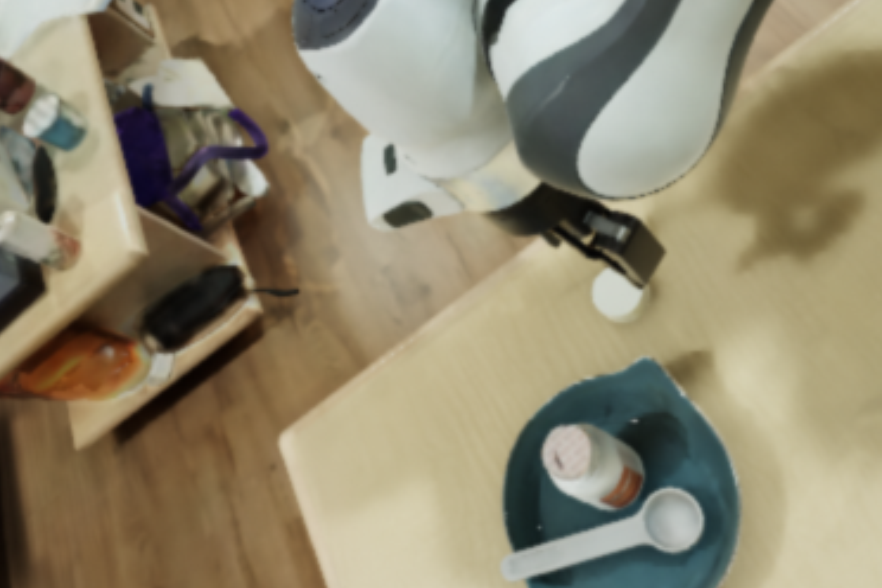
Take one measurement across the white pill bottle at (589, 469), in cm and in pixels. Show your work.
Actual size ≈ 4.9 cm
Opposite edges: (576, 497), (608, 433)
Size in pixels = sqrt((608 - 576)^2 + (497 - 433)^2) = 72 px
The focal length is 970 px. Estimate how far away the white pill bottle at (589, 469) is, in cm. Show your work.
Depth = focal length * actual size / size in pixels = 970 * 4.9 / 72 = 66.0 cm
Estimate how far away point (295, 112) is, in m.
2.277
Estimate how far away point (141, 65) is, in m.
2.464
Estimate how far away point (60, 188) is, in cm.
186.6
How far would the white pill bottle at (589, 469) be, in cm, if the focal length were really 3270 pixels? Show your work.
Depth = focal length * actual size / size in pixels = 3270 * 4.9 / 72 = 222.5 cm
